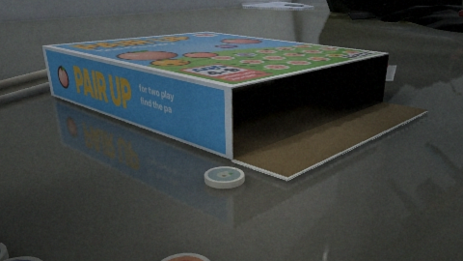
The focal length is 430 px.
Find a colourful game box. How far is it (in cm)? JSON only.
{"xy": [293, 93], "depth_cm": 32.7}
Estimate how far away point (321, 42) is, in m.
0.637
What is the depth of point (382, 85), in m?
0.303
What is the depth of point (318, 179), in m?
0.190
